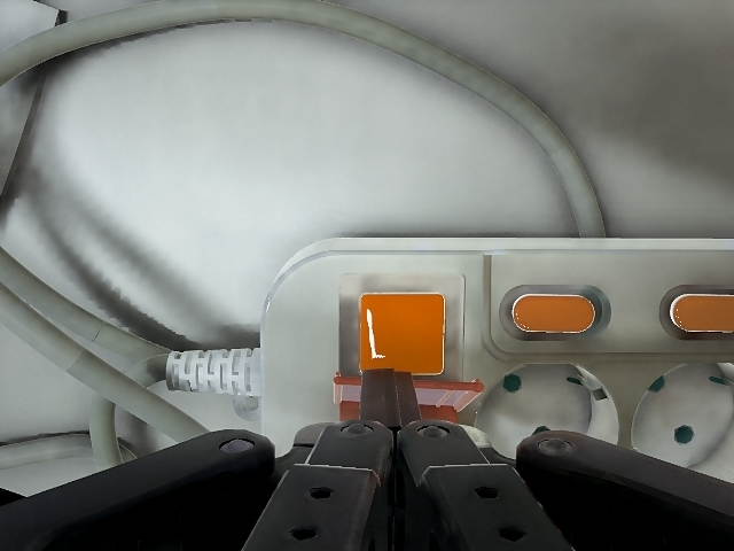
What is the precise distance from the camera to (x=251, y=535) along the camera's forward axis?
71 millimetres

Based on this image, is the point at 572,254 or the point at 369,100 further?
the point at 369,100

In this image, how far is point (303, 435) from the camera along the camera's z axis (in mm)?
121

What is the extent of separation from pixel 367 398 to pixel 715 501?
0.064 metres

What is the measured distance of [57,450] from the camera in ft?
0.731

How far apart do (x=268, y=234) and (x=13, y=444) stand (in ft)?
0.353

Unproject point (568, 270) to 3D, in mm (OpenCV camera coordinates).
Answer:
(52, -1, 178)

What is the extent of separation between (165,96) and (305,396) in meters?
0.106

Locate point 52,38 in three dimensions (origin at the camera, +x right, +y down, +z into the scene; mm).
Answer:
(-91, -68, 199)

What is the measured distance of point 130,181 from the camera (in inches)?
8.61

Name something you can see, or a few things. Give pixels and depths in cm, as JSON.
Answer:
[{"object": "white cables", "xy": [30, 449], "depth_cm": 22.2}, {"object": "power strip cord", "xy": [166, 14], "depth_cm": 20.4}]

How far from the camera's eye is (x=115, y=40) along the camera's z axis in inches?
8.37

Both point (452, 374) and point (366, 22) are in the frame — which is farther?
point (366, 22)

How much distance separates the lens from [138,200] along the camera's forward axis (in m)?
0.220

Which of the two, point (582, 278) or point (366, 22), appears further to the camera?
point (366, 22)

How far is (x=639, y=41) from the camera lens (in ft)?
0.693

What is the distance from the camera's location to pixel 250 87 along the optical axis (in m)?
0.214

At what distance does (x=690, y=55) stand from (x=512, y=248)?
9.2 cm
